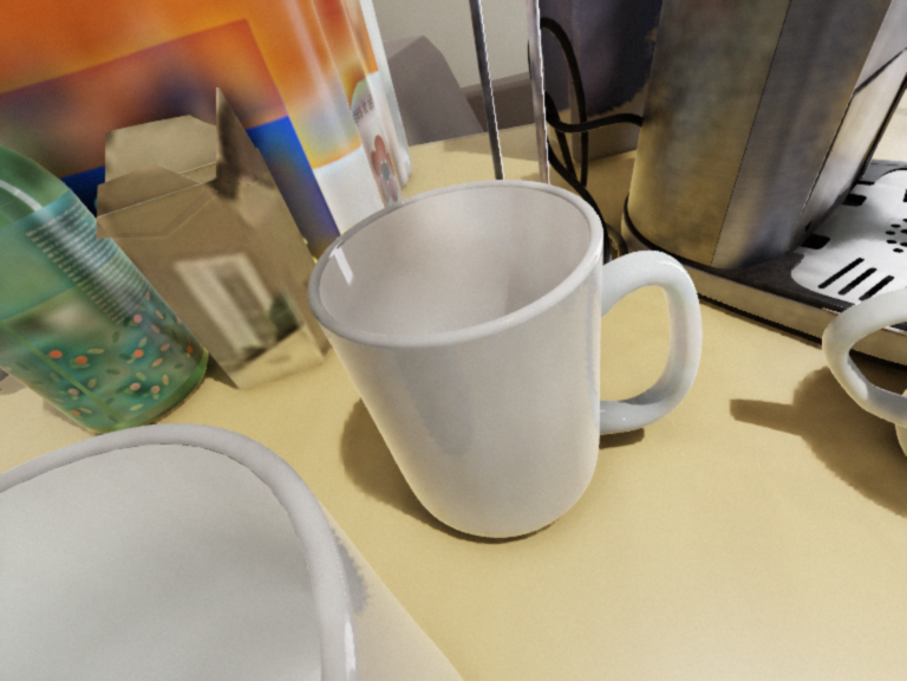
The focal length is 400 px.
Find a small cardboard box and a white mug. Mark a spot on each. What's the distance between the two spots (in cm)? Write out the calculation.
Small cardboard box: at (187, 237), depth ~ 19.6 cm
White mug: at (449, 323), depth ~ 18.5 cm
Gap across the image ~ 13.5 cm
Depth gap = 19.6 - 18.5 = 1.1 cm
Distance = sqrt(gap across the image**2 + depth gap**2) = sqrt(13.5**2 + 1.1**2) = 13.5 cm
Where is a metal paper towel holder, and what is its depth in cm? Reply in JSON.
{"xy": [532, 13], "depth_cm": 19.4}
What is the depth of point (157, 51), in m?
0.196
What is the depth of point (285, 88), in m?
0.218
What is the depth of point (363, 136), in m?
0.337
